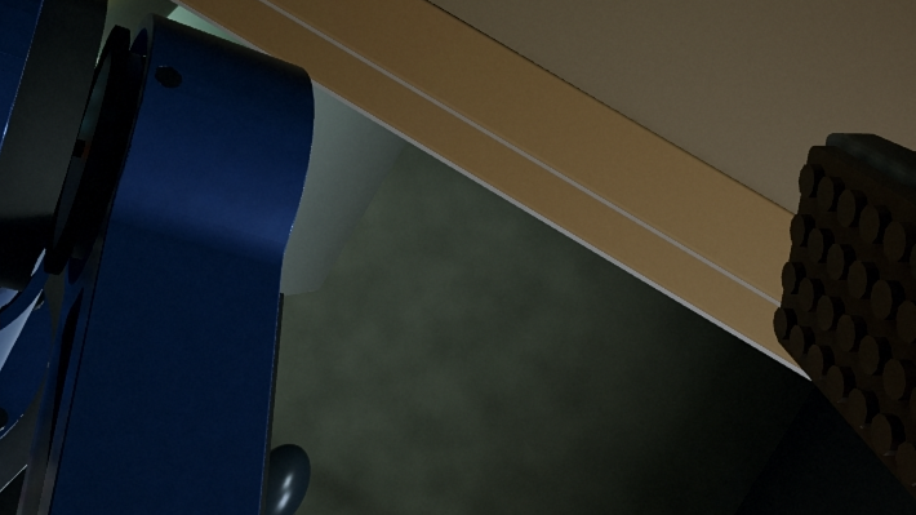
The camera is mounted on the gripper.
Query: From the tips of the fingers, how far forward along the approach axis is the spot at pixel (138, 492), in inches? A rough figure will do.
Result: 3
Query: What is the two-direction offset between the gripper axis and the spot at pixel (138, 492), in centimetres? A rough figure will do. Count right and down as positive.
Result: [-5, 9]
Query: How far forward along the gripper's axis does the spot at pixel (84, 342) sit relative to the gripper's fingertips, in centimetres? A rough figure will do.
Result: 9
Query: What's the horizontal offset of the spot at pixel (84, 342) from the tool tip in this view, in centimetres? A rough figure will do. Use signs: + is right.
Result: -7
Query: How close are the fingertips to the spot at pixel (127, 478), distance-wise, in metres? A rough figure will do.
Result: 0.13
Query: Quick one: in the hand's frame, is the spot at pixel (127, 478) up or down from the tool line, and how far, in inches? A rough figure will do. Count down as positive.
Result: 3
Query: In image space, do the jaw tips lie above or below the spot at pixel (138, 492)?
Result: above
